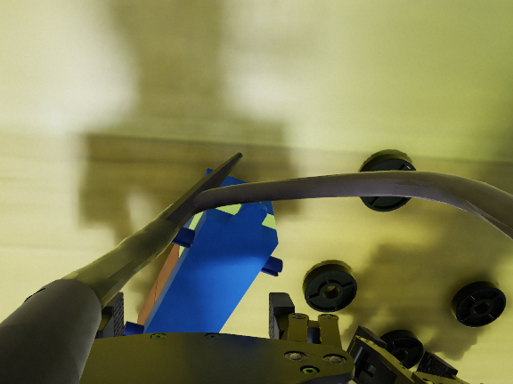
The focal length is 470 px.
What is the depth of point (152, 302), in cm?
21.7
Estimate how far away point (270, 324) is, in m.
0.19
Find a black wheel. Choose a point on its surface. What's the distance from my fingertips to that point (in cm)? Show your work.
Where the fingertips would meet: at (195, 317), depth ~ 19.1 cm
Black wheel: at (492, 299), depth ~ 24.7 cm
Forward = object depth - fingertip depth = 24.7 - 19.1 = 5.6 cm
Right of the fingertips ~ 15.2 cm
Down from the fingertips ~ 0.5 cm
Straight-line distance = sqrt(forward**2 + right**2 + down**2) = sqrt(5.6**2 + 15.2**2 + 0.5**2) = 16.2 cm
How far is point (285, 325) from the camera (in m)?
0.17
